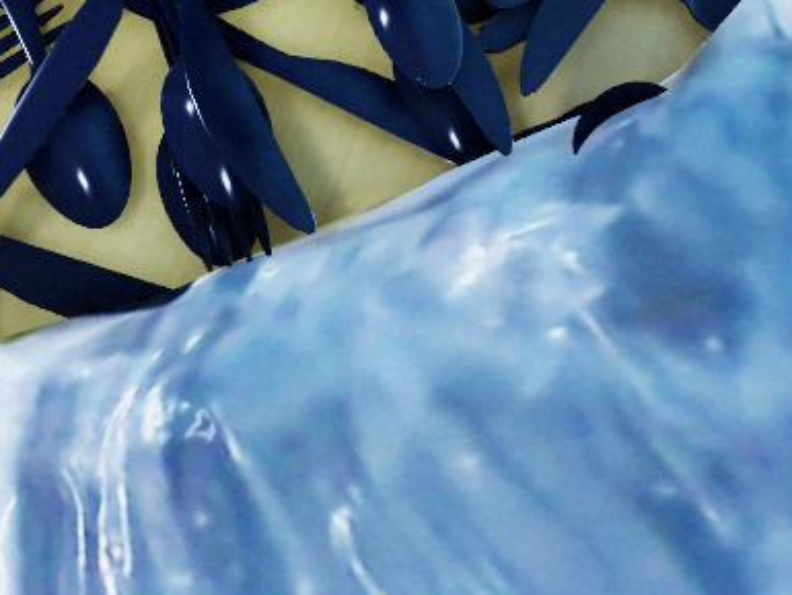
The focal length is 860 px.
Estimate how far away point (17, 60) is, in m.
0.261
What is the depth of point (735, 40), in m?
0.283
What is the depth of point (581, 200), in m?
0.235
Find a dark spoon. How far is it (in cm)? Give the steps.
Location: (87, 163)
Endpoints: (58, 211), (121, 123)
Size in the image = √((121 - 58)² + (211 - 123)²) = 108 px
Physical size ≈ 3.2 cm
Depth = focal length · physical size / size in the image = 860 · 3.2 / 108 = 25.5 cm
